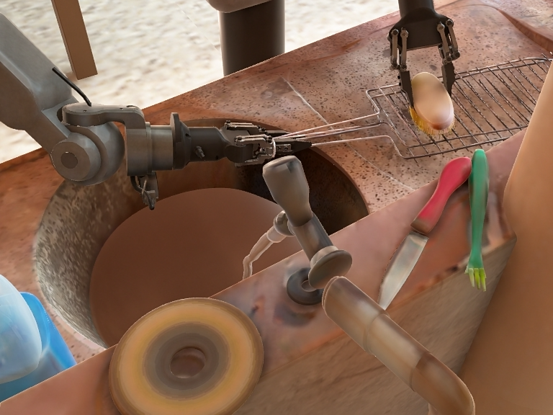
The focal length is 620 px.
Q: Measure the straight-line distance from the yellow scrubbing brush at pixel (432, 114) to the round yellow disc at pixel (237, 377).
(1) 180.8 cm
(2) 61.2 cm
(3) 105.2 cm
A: 2
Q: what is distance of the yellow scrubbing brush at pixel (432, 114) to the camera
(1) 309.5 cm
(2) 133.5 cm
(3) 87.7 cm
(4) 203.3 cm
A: 3
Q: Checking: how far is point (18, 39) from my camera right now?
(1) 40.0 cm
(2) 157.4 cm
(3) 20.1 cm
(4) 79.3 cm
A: 4
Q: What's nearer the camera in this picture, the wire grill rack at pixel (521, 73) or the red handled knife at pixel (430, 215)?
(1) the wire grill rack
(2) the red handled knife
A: 2
